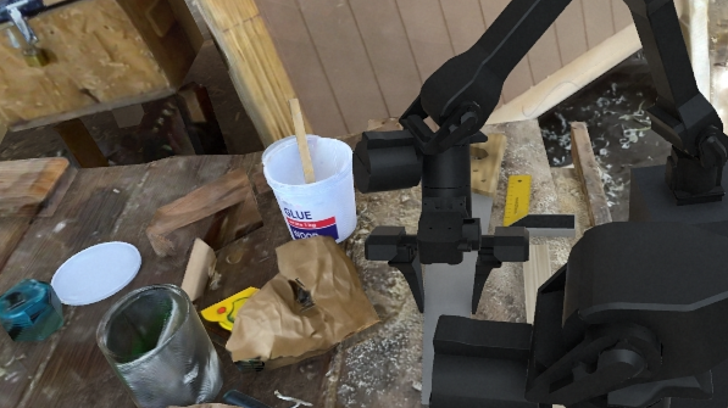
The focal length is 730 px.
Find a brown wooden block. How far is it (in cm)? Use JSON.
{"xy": [209, 207], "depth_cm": 104.9}
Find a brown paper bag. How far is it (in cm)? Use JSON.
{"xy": [338, 308], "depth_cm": 89.5}
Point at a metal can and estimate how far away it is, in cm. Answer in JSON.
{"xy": [188, 370], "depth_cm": 79.5}
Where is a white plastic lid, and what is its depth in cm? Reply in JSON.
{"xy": [85, 275], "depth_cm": 104.9}
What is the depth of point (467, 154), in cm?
81.5
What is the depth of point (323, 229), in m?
1.012
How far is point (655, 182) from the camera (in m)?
1.059
